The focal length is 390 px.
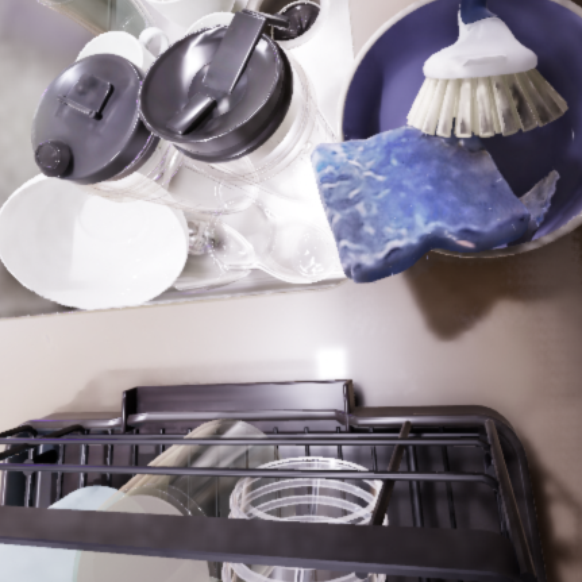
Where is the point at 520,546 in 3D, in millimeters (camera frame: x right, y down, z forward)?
(55, 56, 98)

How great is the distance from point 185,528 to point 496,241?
133mm

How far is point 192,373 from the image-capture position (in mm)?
262

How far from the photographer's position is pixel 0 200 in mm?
449

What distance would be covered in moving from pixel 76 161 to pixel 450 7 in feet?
0.83

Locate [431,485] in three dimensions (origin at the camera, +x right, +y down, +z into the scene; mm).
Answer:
(71, 88, 205)

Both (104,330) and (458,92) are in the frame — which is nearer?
(458,92)

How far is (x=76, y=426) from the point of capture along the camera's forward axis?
26.5 cm

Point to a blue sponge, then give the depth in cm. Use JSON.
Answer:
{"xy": [442, 188], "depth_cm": 14.3}

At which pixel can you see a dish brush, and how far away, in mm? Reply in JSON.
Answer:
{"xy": [461, 81], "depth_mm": 137}

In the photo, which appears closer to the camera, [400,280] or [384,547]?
[384,547]

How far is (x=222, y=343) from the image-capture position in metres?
0.25

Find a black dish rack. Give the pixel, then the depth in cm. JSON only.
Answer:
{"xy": [434, 484], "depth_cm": 20.4}

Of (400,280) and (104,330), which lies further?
(104,330)

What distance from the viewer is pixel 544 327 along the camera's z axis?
0.18m

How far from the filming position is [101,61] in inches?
10.74

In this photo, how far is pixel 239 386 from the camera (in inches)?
9.55

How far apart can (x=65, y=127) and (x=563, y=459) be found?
0.35 meters

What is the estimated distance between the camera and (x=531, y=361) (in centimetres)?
18.5

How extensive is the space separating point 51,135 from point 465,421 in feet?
1.02
